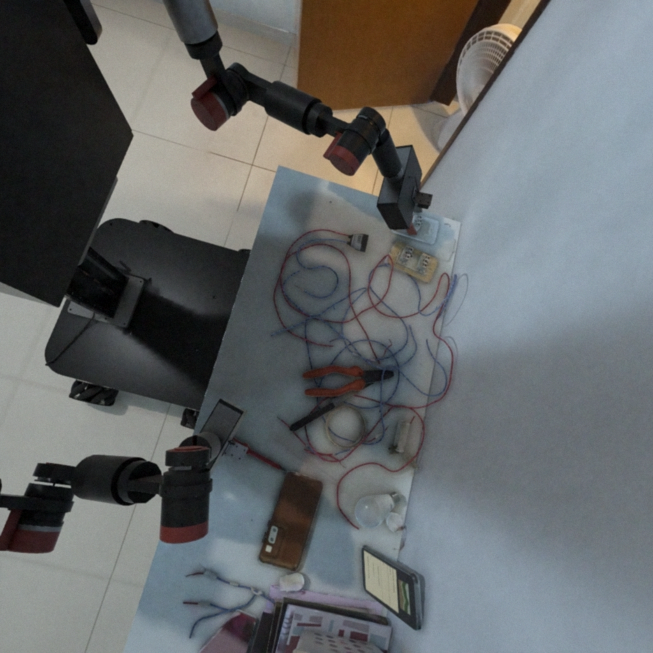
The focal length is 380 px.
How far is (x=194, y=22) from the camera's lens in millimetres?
580

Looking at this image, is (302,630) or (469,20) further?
(469,20)

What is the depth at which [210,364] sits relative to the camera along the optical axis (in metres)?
1.253

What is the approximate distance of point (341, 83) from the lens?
1693 mm

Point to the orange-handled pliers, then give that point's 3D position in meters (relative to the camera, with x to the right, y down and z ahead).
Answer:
(372,375), at (0.099, 0.105, 0.820)

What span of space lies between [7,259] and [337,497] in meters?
0.658

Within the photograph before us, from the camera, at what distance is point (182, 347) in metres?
1.252

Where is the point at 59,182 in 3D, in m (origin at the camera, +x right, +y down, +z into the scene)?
(-0.327, -0.176, 0.468)

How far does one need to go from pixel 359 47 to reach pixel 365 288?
122.4cm

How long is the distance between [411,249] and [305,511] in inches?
23.66

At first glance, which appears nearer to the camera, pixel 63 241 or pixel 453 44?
pixel 63 241

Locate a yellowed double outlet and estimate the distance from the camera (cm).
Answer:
(418, 261), 88.8 cm

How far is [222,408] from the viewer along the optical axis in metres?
0.607

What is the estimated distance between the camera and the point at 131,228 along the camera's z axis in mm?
1310

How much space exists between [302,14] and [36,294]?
4.603 ft

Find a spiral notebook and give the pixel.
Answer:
(289, 639)

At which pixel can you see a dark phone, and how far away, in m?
(405, 601), 0.631 m

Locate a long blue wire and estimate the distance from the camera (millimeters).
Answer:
(398,368), 829 millimeters

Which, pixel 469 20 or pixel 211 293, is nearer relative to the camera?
pixel 211 293

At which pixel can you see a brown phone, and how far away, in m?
(298,520), 0.748 m

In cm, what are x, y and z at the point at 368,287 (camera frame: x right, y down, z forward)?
(9.6, -8.8, 86.8)

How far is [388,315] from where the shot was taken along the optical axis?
2.788ft

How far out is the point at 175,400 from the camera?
1.217 metres
